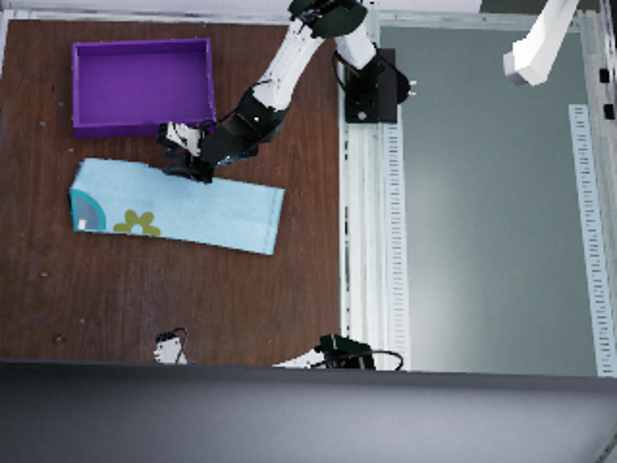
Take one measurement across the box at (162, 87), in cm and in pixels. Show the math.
Actual size: about 29.3 cm
Edges: (73, 91), (213, 85)
Size in the image = sqrt((213 - 73)^2 + (91 - 85)^2) = 140 px
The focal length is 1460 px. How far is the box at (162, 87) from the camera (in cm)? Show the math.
Depth = focal length * actual size / size in the image = 1460 * 29.3 / 140 = 305.6 cm
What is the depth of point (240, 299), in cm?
278.8
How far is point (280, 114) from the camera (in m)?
2.74
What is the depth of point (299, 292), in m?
2.80
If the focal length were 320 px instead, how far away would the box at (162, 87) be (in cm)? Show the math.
Depth = focal length * actual size / size in the image = 320 * 29.3 / 140 = 67.0 cm
